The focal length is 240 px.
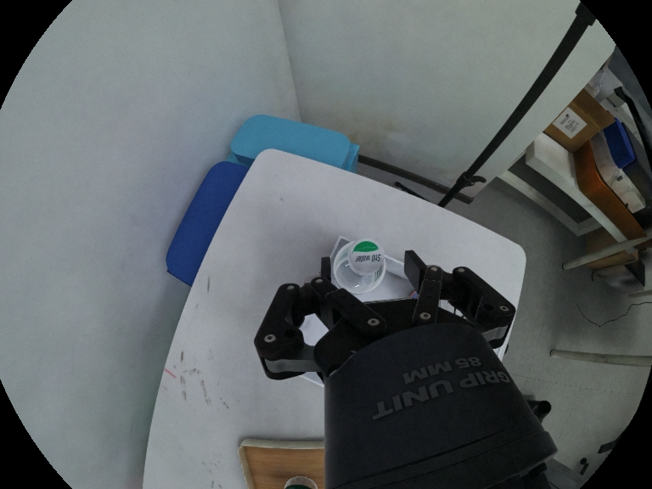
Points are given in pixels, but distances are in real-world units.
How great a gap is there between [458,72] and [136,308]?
96.2cm

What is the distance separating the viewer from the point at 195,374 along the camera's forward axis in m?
0.360

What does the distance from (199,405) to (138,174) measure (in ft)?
1.443

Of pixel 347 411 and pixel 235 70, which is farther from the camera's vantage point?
pixel 235 70

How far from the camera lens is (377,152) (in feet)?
3.059

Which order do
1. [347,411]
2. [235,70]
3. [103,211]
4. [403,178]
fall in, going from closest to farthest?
[347,411] → [103,211] → [235,70] → [403,178]

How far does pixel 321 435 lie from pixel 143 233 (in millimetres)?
504

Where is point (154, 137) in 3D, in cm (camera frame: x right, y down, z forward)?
(-30.8, -19.3, 33.2)

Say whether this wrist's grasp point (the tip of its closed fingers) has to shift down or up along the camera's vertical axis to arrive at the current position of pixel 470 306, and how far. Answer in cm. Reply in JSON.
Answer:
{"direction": "down", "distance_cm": 2.4}

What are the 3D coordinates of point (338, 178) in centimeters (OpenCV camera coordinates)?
(2.3, -12.1, 43.7)

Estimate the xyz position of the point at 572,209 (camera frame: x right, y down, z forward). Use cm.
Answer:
(152.4, -21.8, 93.5)

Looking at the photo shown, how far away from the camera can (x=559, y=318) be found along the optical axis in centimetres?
80.2

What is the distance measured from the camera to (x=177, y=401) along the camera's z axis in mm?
346

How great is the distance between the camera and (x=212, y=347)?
1.223ft

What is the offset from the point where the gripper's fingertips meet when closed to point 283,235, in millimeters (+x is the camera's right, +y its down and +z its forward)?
(-110, -31, 207)

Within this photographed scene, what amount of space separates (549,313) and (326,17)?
1.502 m

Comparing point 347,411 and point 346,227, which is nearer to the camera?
point 347,411

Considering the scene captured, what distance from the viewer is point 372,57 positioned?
513mm

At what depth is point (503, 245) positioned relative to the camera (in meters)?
0.391

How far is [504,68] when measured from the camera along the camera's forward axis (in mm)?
358

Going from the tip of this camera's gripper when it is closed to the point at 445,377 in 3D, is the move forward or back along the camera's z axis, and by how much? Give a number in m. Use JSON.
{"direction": "back", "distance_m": 0.156}

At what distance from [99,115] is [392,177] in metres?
1.023

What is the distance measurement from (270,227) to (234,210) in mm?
83

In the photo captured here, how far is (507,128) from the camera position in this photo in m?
0.290

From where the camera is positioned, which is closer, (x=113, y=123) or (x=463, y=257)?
(x=113, y=123)

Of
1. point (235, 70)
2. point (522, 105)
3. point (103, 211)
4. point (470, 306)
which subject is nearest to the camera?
point (470, 306)

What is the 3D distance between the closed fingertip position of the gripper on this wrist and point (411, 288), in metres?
0.209
